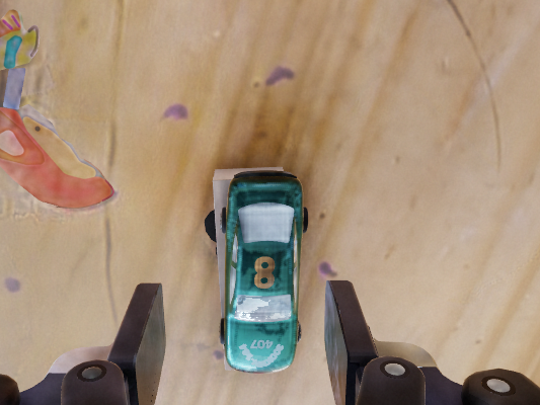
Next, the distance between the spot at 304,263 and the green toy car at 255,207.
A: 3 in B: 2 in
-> B
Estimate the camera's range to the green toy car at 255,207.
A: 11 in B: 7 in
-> B
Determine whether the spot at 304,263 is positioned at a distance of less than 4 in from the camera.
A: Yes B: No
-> B
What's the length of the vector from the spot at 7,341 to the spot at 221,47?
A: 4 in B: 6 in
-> B
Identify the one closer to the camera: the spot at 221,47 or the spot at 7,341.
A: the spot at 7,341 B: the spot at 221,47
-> B
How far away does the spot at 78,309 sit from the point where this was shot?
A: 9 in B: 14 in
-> A
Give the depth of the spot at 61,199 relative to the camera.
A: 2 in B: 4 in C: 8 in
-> C
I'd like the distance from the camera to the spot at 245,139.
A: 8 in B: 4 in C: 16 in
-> A
